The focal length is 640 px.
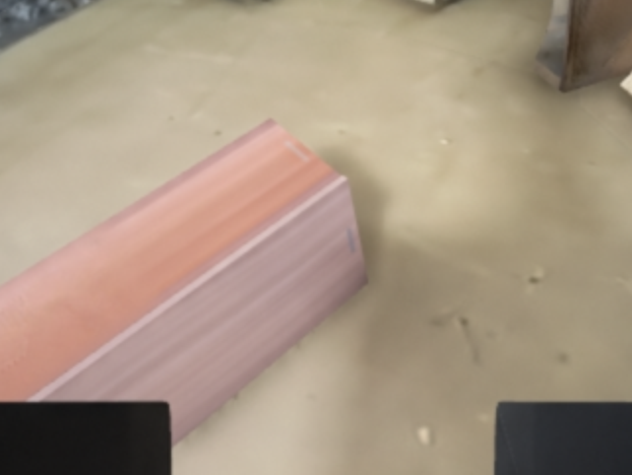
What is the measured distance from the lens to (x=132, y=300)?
150mm

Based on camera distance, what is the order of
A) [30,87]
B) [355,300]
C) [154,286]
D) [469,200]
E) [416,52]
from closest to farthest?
1. [154,286]
2. [355,300]
3. [469,200]
4. [416,52]
5. [30,87]

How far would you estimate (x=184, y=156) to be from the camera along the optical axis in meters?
0.266

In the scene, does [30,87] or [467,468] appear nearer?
[467,468]

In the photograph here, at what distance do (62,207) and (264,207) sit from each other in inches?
4.90

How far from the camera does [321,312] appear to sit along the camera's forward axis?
18.9cm

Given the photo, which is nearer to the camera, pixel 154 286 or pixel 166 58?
pixel 154 286

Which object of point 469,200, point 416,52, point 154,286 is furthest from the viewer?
point 416,52

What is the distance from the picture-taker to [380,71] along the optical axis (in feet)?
0.948

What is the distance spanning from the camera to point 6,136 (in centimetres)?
29.6

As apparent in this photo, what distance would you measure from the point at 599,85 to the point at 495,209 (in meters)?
0.086

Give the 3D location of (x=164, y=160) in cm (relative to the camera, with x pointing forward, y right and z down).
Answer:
(26.7, -6.3, -3.2)

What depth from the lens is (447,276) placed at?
197 mm

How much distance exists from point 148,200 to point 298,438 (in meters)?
0.073

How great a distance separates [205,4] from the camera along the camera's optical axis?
36.7cm

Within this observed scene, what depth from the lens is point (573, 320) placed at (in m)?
0.178

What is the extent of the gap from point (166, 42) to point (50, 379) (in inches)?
9.62

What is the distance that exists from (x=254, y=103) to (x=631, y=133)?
15.6cm

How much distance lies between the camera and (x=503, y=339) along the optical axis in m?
0.177

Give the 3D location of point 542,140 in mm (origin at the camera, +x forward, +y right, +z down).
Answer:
(235, 85, -36)

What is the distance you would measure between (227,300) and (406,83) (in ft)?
0.516

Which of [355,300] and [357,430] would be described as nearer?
[357,430]

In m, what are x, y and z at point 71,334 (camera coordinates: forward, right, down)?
(0.145, -0.054, 0.021)
